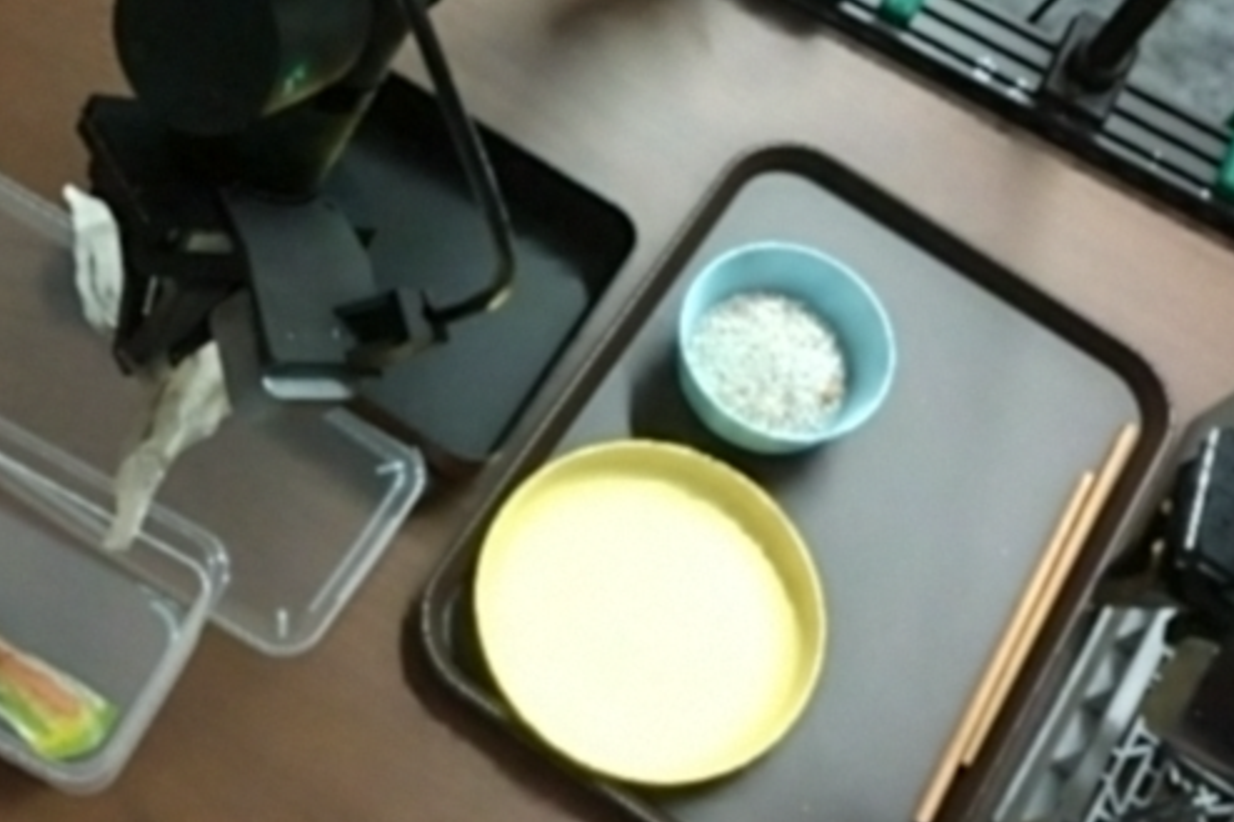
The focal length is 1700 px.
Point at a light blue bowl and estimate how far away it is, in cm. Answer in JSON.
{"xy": [860, 391], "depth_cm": 95.1}
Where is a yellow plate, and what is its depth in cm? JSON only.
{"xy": [660, 613], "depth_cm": 91.0}
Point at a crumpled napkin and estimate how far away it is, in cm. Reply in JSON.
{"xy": [158, 433], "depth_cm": 70.3}
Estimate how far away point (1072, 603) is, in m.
0.93
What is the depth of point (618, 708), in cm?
88.7
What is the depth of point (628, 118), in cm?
103.3
